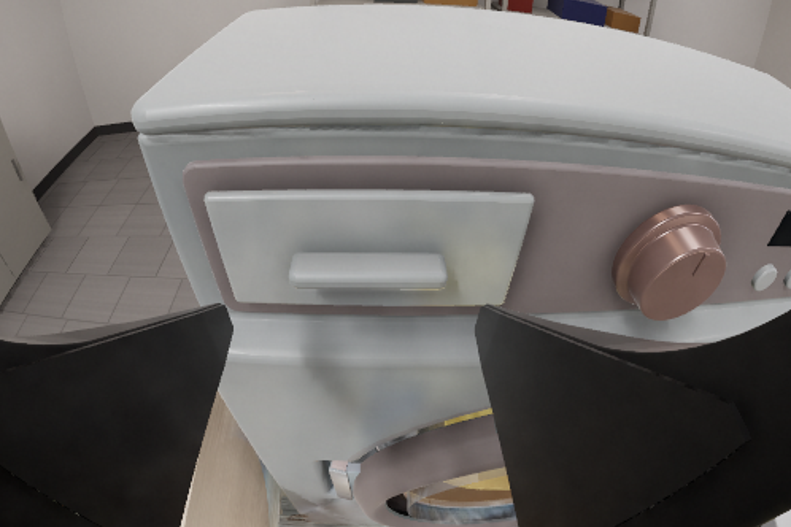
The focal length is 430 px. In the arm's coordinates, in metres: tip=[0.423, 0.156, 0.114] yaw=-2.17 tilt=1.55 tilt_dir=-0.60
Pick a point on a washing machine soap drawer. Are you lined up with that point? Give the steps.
Washing machine soap drawer: at (426, 253)
Spot straight below the gripper: (363, 486)
Error right in the image ≈ 0.024 m
Error up in the image ≈ 0.024 m
Image right, in the arm's axes = (cos(yaw), sin(yaw)) = (cos(-2.17), sin(-2.17)) = (-0.564, -0.826)
Image up, in the arm's axes = (-sin(yaw), cos(yaw)) = (0.826, -0.564)
Move = error right · image right + error up · image up = 0.024 · (-0.564, -0.826) + 0.024 · (0.826, -0.564) = (0.006, -0.033) m
Goal = tip + move = (0.423, 0.156) + (0.006, -0.033) = (0.429, 0.123) m
Distance to move = √(0.006² + (-0.033)²) = 0.034 m
Lined up (within 0.02 m)? 0.034 ≥ 0.02, so no
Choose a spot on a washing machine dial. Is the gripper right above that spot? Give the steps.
Washing machine dial: at (669, 254)
Spot straight below the gripper: (363, 486)
Error right in the image ≈ 0.106 m
Error up in the image ≈ 0.012 m
Image right, in the arm's axes = (cos(yaw), sin(yaw)) = (cos(-2.17), sin(-2.17)) = (-0.564, -0.826)
Image up, in the arm's axes = (-sin(yaw), cos(yaw)) = (0.826, -0.564)
Move = error right · image right + error up · image up = 0.106 · (-0.564, -0.826) + 0.012 · (0.826, -0.564) = (-0.050, -0.094) m
Goal = tip + move = (0.423, 0.156) + (-0.050, -0.094) = (0.373, 0.062) m
Distance to move = √((-0.050)² + (-0.094)²) = 0.106 m
Lined up (within 0.02 m)? 0.106 ≥ 0.02, so no
